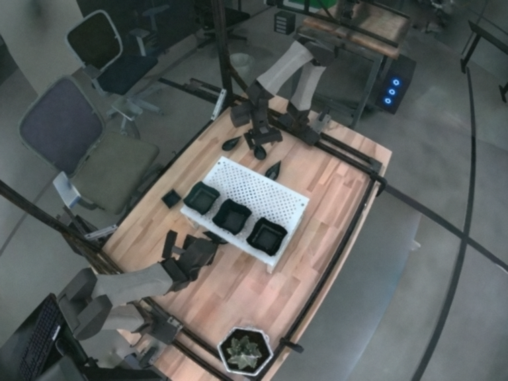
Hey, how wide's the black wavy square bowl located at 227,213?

8.3cm.

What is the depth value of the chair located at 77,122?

125.6cm.

